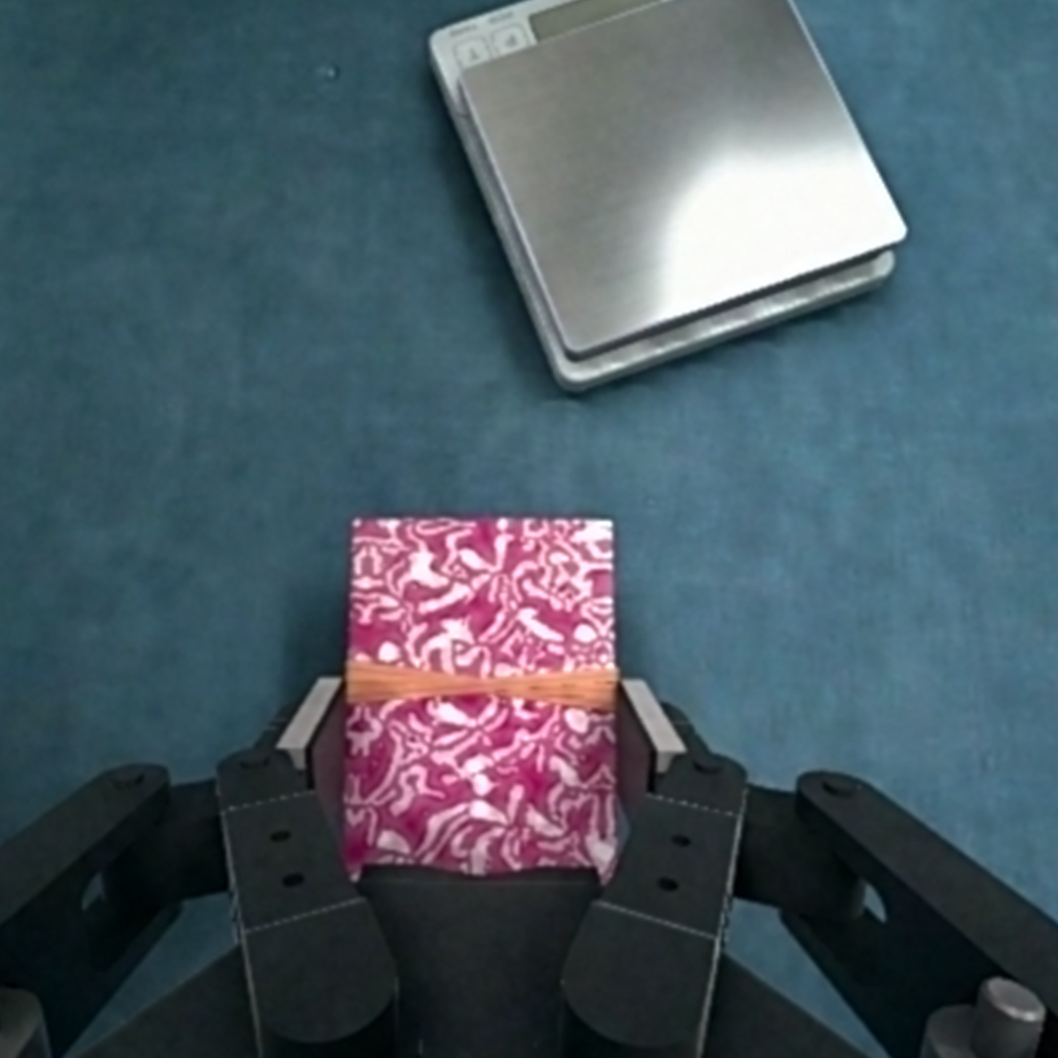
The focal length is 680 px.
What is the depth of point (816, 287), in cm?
19.8
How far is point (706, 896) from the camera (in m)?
0.073
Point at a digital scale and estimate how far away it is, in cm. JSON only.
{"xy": [575, 102], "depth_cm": 19.9}
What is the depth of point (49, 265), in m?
0.218
